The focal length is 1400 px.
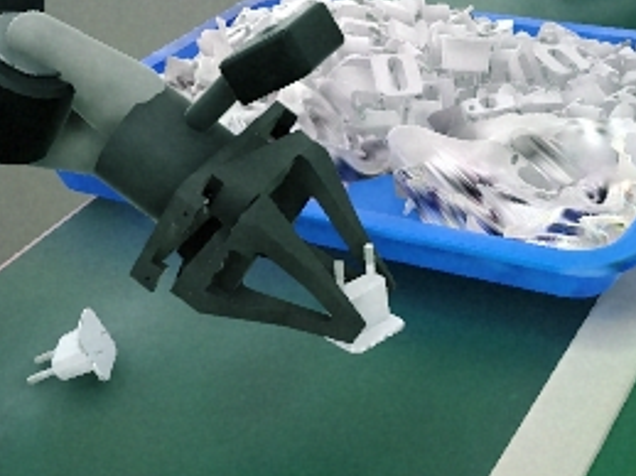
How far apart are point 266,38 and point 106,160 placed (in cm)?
10.8

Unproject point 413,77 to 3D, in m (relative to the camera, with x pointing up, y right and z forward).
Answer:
(0.108, 0.064, 0.943)

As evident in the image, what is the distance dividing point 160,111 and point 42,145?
0.058 meters

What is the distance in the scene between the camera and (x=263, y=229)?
62.0 centimetres

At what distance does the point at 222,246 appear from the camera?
630 millimetres

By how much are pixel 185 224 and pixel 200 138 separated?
0.050 meters

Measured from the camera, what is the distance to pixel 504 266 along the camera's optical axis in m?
0.790

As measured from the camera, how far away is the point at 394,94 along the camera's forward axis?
36.74 inches

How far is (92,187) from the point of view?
0.937 metres

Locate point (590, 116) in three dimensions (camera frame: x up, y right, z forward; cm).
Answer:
(7.8, 17.4, 89.3)

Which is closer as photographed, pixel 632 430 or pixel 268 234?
pixel 268 234

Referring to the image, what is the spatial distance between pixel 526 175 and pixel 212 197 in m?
0.299

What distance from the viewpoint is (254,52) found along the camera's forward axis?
0.597m

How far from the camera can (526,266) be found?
29.85 inches

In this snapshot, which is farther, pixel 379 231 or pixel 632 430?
pixel 379 231

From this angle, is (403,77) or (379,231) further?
(403,77)

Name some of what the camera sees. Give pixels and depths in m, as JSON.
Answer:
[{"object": "white plug", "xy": [359, 295], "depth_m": 0.655}]

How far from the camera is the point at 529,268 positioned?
0.782 m
